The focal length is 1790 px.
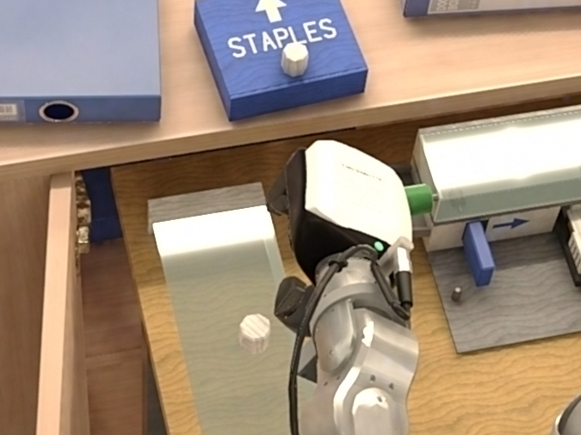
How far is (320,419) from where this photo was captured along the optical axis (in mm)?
1085

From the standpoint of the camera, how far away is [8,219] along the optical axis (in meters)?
1.427

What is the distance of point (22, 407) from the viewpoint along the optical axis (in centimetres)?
171.7

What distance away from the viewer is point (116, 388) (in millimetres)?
2193

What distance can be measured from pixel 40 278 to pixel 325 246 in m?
0.408

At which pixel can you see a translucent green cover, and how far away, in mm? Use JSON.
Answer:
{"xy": [522, 166], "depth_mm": 1420}

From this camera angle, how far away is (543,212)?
4.771ft

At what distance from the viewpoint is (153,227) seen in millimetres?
1454

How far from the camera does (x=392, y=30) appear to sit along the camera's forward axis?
1.451 meters

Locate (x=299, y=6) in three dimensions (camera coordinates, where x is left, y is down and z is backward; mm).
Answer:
(-8, -167, -1416)

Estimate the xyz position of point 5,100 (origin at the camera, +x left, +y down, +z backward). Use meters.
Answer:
(0.213, -0.088, -1.347)

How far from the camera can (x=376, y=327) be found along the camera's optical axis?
1.102 metres
